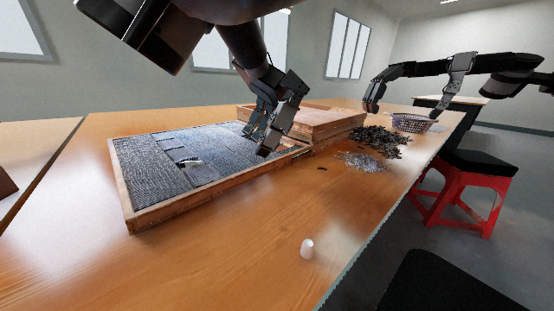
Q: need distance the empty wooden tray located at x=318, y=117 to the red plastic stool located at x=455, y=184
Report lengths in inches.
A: 46.5 in
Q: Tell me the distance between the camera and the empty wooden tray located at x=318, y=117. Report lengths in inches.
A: 25.8 in
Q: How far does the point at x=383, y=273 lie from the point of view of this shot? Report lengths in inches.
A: 36.1 in
